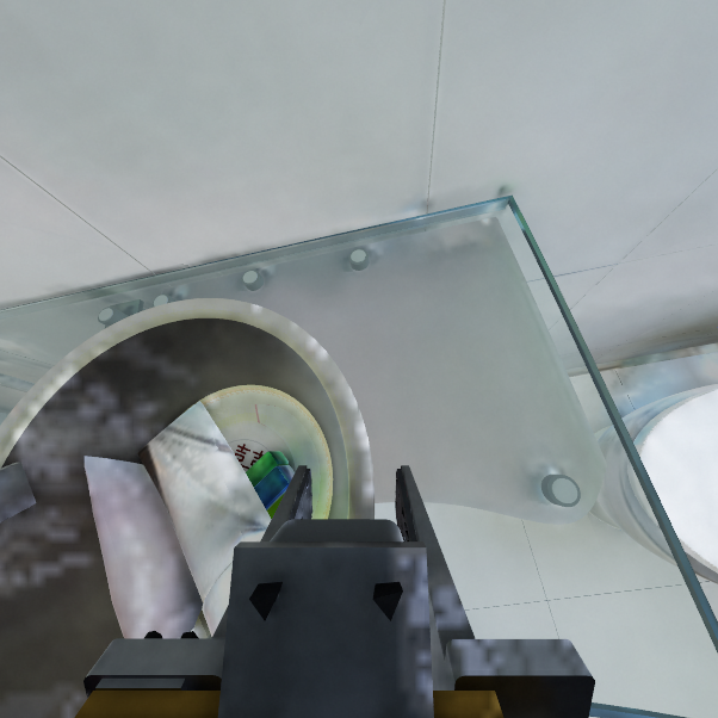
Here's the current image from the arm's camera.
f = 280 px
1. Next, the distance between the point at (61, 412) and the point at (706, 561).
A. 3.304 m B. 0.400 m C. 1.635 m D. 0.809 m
D. 0.809 m
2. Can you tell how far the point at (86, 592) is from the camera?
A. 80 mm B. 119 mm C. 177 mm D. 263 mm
C. 177 mm
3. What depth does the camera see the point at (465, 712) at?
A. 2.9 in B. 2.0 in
B. 2.0 in
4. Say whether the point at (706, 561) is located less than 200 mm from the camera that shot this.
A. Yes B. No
B. No
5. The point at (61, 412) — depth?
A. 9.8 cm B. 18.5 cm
B. 18.5 cm
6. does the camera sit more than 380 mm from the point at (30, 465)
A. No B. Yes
A. No
